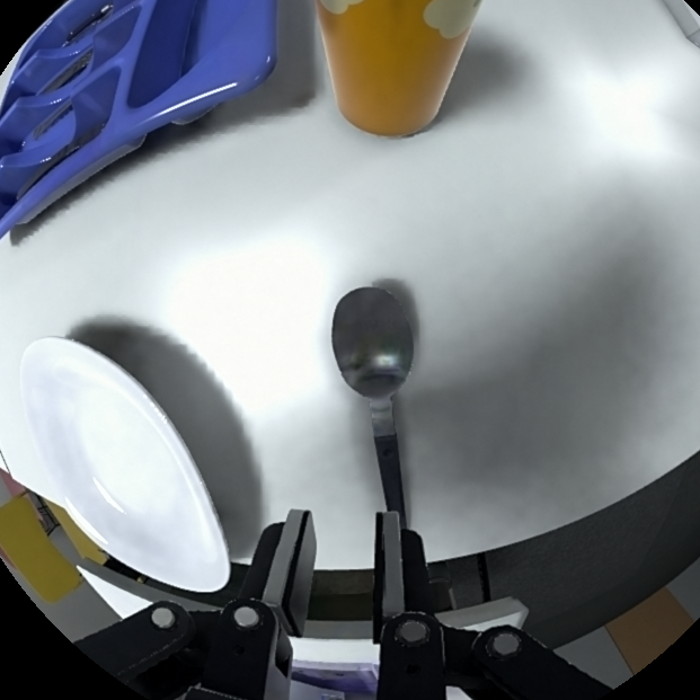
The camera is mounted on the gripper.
depth from camera for the spoon seen at x=380, y=360 Answer: ~159 millimetres
Which is nearer in depth, pixel x=383, y=164 or pixel x=311, y=627? Answer: Pixel x=383, y=164
Estimate how far from the lens the white plate seen at x=159, y=489 is. Answer: ~191 millimetres
